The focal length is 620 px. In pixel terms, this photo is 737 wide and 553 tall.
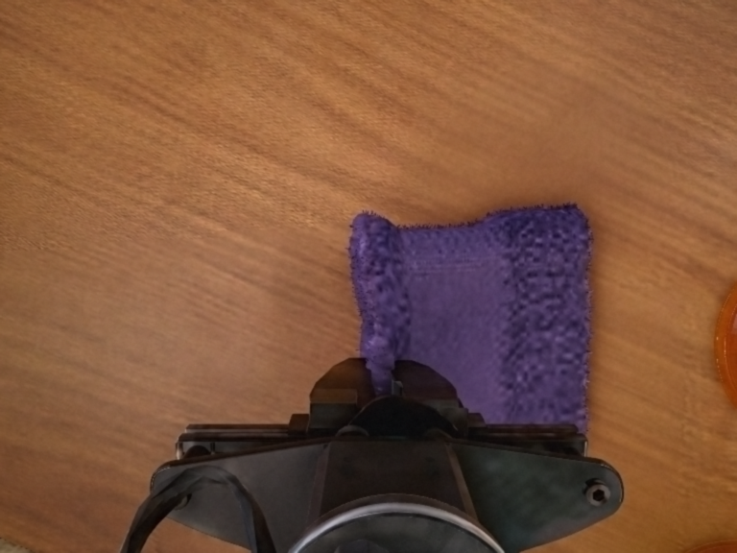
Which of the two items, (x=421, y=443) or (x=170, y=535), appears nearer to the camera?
(x=421, y=443)

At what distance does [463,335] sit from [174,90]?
14.7cm

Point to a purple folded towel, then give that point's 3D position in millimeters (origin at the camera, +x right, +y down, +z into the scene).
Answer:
[503,334], at (50, 22, 232)

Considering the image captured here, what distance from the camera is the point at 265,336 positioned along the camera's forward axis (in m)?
0.260

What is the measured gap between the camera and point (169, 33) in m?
0.244

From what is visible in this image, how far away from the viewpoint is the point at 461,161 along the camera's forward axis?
0.821 ft

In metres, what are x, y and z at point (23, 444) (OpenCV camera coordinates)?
(-0.147, 0.071, 0.266)

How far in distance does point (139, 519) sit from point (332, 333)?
15.9cm

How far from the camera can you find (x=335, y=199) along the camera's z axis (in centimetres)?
25.2

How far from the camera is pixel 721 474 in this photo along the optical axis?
26.8 centimetres

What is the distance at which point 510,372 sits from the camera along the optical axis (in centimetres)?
23.5

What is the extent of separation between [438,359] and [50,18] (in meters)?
0.198

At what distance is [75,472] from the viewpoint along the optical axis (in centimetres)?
26.7

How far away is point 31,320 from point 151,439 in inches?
2.75

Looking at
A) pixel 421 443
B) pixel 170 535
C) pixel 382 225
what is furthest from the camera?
pixel 170 535

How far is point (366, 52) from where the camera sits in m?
0.245

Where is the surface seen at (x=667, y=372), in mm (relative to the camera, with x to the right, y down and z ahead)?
(125, 40, 262)

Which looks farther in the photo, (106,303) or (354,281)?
(106,303)
